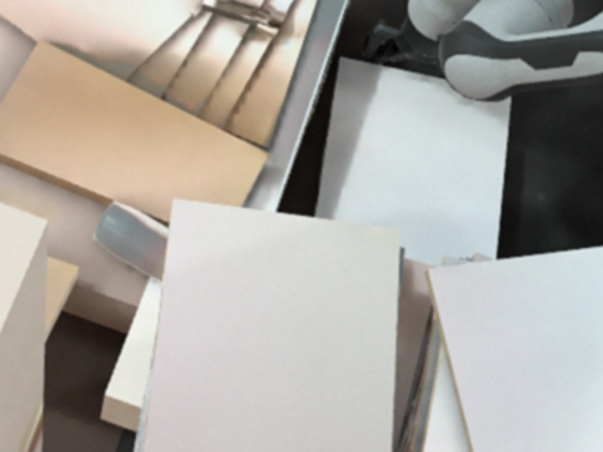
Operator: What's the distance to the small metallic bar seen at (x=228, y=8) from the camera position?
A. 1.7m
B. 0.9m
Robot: A
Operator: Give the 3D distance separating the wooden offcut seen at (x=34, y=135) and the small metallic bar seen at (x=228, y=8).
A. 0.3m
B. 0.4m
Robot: A
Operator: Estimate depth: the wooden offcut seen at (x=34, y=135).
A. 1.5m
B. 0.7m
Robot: A
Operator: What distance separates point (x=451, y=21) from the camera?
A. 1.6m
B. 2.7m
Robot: A
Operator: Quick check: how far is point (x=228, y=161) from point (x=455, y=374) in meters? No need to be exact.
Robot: 0.4m.
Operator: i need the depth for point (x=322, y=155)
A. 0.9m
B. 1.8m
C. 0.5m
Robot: B
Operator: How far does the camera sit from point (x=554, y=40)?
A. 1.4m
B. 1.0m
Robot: A
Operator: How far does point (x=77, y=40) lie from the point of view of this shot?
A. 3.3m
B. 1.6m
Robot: B
